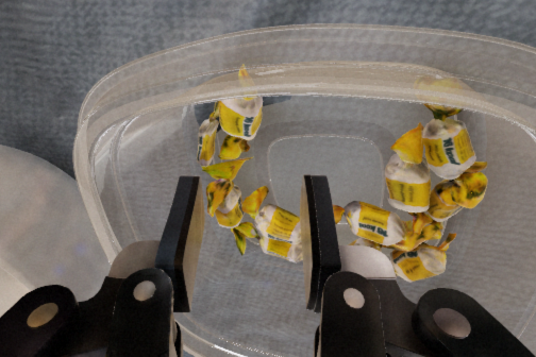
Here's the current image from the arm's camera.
To line up with the yellow wrapped candies at pixel (419, 261), the gripper must shift right.
Along where the gripper points, the separation between its tips and the yellow wrapped candies at pixel (419, 261) is 21 millimetres.
To be level with the yellow wrapped candy at pixel (236, 111), the gripper must still advance 40 millimetres.
The point at (272, 211) lies roughly 71 millimetres from the fingertips.
To line the gripper up with the yellow wrapped candy at pixel (236, 111), it needs to move 6 millimetres left.
